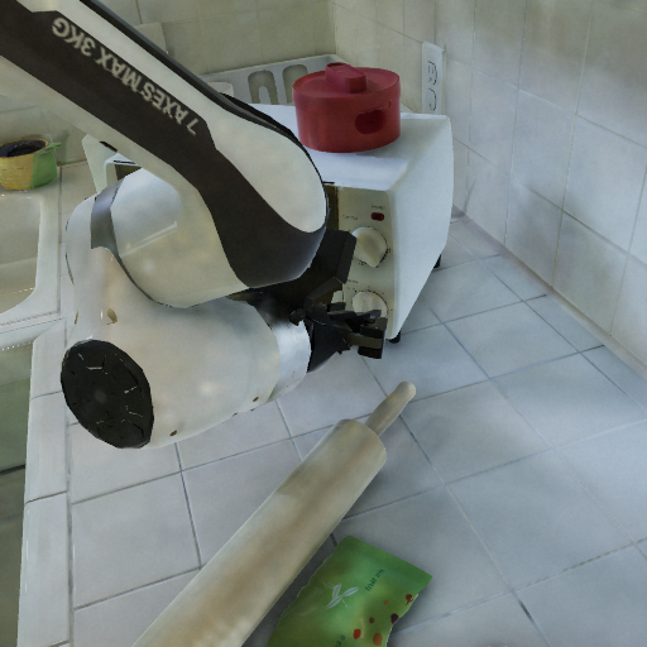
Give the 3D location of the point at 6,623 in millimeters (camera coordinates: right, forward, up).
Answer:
(-527, 1092, -499)

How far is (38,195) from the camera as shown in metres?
1.204

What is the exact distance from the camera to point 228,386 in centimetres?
42.1

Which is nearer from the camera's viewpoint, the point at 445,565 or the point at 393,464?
the point at 445,565

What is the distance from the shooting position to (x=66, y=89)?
29.6cm

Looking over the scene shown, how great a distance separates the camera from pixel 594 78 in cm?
65.5

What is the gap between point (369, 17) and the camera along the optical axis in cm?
115.9

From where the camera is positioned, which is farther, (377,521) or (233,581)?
(377,521)

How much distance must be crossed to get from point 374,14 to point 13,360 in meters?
0.814

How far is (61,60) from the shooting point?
0.288 m

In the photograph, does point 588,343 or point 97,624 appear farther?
point 588,343

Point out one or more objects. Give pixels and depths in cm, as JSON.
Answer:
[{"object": "wooden rolling pin", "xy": [263, 542], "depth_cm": 49.2}, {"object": "red container", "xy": [354, 94], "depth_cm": 69.9}, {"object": "green packet", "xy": [356, 569], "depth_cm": 50.6}]

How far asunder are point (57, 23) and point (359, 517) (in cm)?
43.9

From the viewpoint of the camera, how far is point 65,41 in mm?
289

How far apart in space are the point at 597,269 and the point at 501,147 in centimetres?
22.3

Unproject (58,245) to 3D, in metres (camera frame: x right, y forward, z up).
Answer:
(-0.419, 1.038, 0.123)

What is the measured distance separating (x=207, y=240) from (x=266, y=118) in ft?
0.440

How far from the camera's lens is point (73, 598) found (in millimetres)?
531
